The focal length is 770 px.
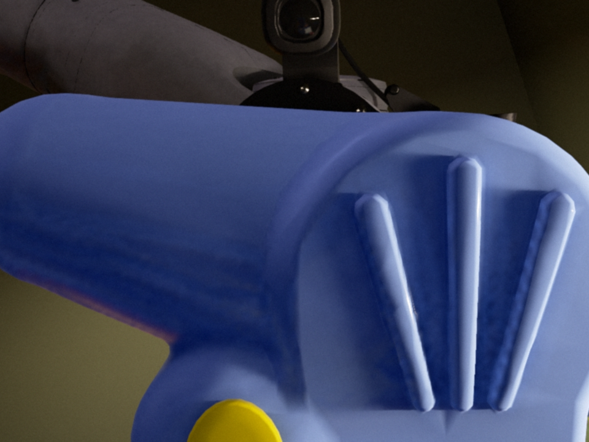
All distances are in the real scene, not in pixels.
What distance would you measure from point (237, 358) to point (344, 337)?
0.046 ft

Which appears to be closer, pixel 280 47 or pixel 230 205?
pixel 230 205

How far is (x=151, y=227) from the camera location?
9.3cm

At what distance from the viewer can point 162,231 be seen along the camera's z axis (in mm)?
92

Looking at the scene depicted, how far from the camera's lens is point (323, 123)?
3.93 inches

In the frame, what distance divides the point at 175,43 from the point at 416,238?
357 millimetres

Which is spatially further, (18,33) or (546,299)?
(18,33)

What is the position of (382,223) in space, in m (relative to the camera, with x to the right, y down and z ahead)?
(0.010, 0.000, 0.086)

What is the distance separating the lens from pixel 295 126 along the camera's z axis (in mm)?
99

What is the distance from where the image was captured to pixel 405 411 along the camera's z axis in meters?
0.09

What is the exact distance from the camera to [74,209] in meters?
0.09

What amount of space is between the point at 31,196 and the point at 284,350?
0.119ft

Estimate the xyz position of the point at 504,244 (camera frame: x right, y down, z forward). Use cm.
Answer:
(2.4, 0.3, 8.7)

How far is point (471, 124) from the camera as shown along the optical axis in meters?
0.09

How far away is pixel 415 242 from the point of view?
3.44 inches

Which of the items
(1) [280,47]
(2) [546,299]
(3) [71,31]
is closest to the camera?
(2) [546,299]
